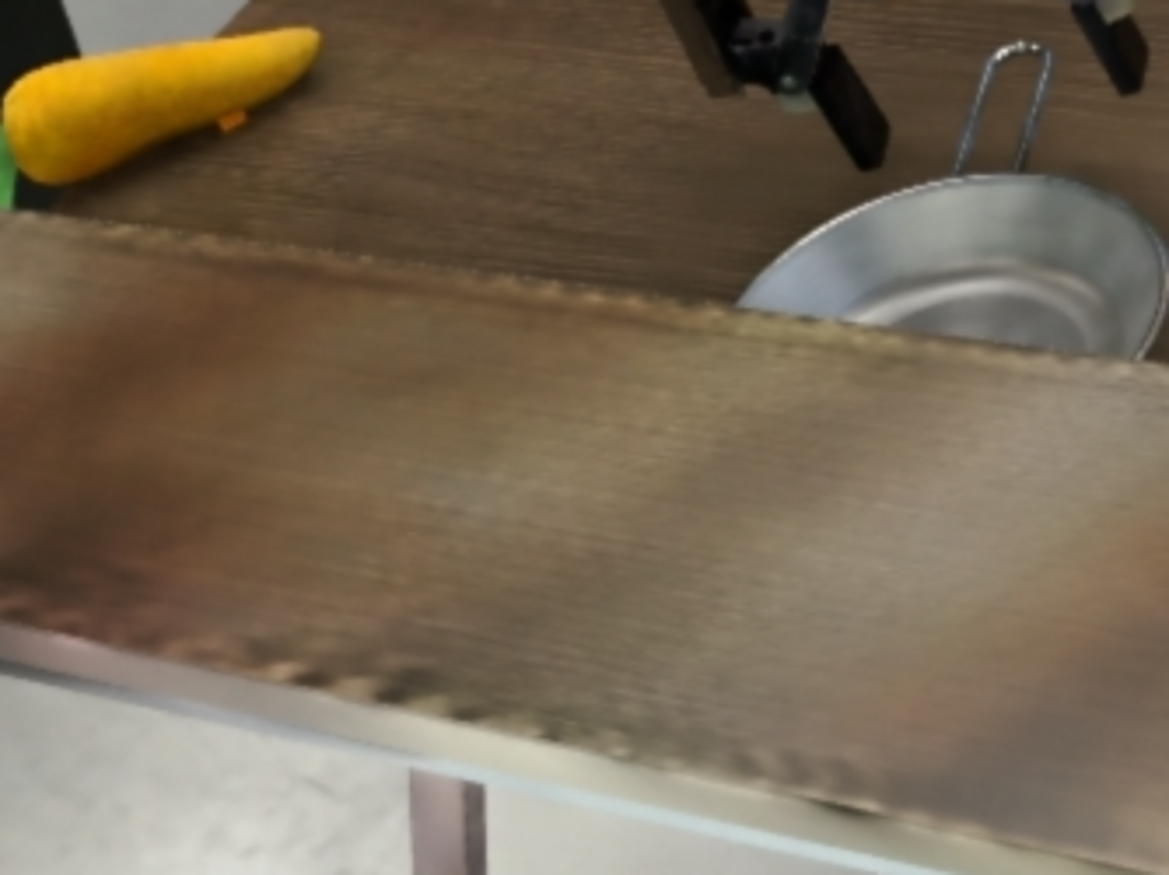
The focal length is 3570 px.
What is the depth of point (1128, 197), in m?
1.086
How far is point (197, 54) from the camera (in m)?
1.254
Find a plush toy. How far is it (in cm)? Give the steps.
Location: (75, 134)
Endpoints: (81, 59), (119, 164)
Size in pixels = sqrt((119 - 81)^2 + (164 - 59)^2) = 112 px
Actual size ≈ 4.0 cm
Distance = focal length * actual size / size in pixels = 3570 * 4.0 / 112 = 127.5 cm
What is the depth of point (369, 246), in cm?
118.0
